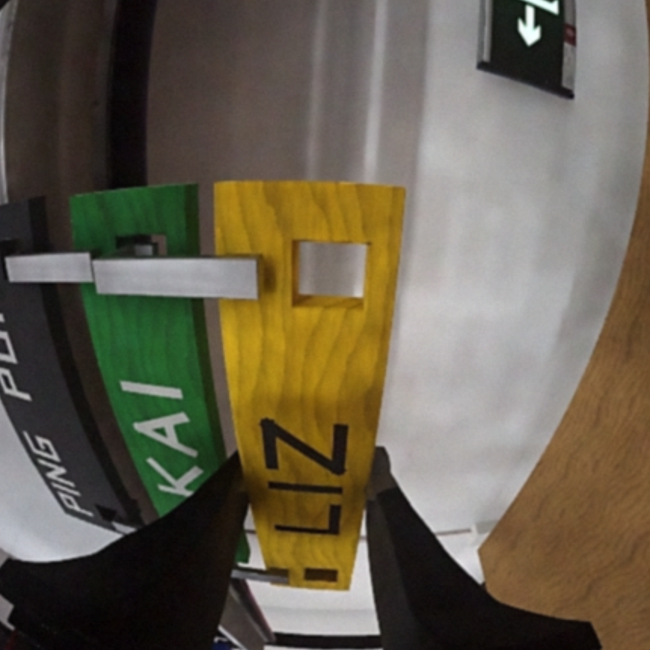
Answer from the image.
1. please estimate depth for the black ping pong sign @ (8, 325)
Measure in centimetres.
I'd say 8.7 centimetres.
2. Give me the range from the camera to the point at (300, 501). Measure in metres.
The camera is 0.094 metres from the point at (300, 501).
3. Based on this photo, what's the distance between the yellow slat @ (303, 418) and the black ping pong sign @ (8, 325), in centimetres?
Roughly 11.1 centimetres in a straight line.
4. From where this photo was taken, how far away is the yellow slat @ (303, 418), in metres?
The camera is 0.080 metres from the yellow slat @ (303, 418).
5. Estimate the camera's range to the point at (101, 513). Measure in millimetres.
Somewhere near 130 millimetres.
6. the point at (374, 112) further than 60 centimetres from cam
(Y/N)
N
